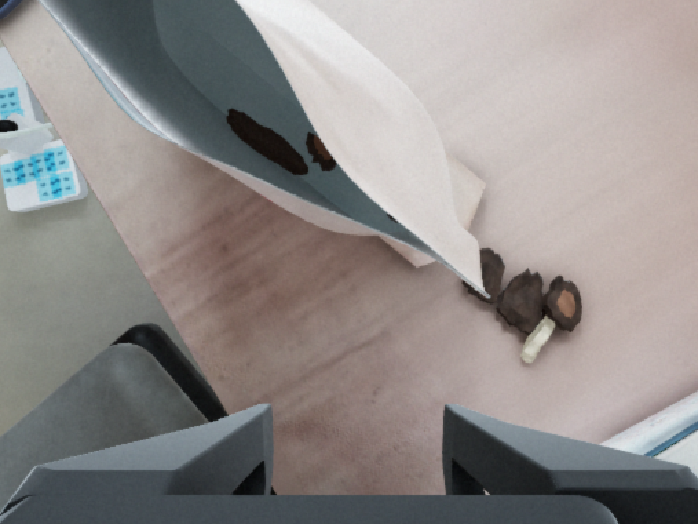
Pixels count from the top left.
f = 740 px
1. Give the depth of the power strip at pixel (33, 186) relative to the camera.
95.6 centimeters
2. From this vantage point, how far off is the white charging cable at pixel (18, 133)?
61.5 centimeters
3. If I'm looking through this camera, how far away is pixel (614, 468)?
8.9 centimeters
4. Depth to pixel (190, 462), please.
9.4 centimeters
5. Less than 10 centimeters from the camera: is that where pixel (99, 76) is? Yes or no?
no
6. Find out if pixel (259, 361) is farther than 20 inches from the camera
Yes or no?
no
